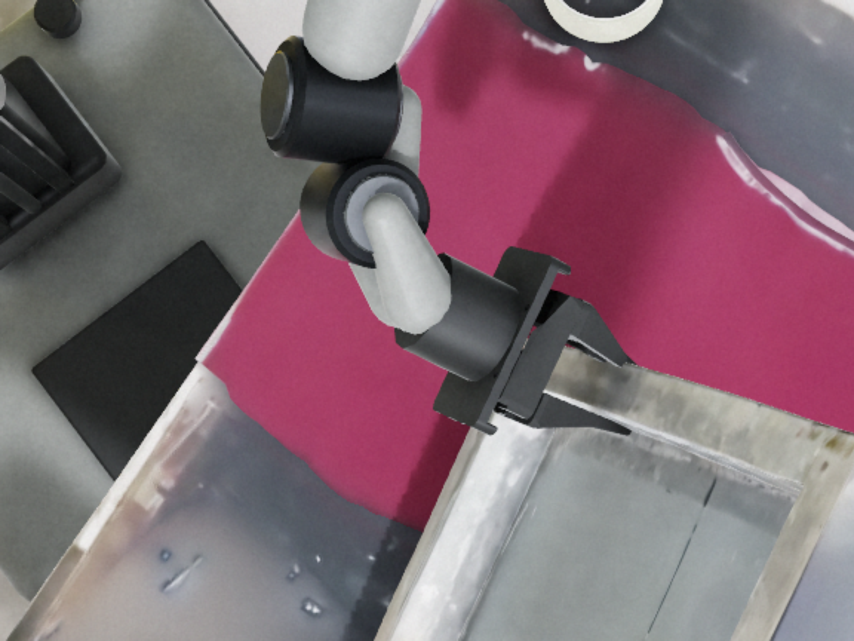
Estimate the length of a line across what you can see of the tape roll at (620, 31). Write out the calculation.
Real size: about 6.4 cm
Opposite edges: (556, 21), (650, 21)
Size in the image = 650 - 556 = 94 px
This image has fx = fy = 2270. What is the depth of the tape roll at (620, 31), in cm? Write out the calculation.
Distance = focal length * real size / size in the image = 2270 * 6.4 / 94 = 154.6 cm
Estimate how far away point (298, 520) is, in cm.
150.7
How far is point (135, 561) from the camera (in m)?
1.50
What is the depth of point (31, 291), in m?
2.11
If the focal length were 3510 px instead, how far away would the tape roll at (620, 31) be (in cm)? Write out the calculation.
Distance = focal length * real size / size in the image = 3510 * 6.4 / 94 = 239.0 cm
